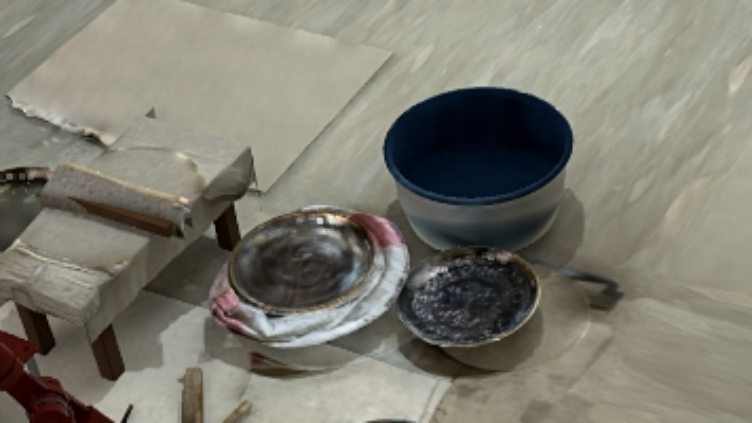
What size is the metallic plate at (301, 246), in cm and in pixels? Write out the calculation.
Physical size ≈ 32.3 cm
Opposite edges: (230, 260), (376, 260)
Size in pixels = 376 − 230 = 146 px
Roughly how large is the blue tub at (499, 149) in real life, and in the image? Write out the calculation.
Physical size ≈ 38.8 cm
Opposite edges: (389, 169), (566, 169)
Size in pixels = 566 − 389 = 177 px
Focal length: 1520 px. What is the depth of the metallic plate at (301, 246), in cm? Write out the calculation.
Depth = focal length × physical size ÷ size in pixels = 1520 × 32.3 ÷ 146 = 336.3 cm
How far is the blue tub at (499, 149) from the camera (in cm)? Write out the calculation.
Depth = focal length × physical size ÷ size in pixels = 1520 × 38.8 ÷ 177 = 333.2 cm
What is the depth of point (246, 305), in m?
3.219
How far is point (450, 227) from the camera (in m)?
3.331
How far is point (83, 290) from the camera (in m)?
3.018
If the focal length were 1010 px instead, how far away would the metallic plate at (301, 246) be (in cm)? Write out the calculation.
Depth = focal length × physical size ÷ size in pixels = 1010 × 32.3 ÷ 146 = 223.4 cm
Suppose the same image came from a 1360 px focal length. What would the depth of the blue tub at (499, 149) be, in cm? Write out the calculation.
Depth = focal length × physical size ÷ size in pixels = 1360 × 38.8 ÷ 177 = 298.1 cm
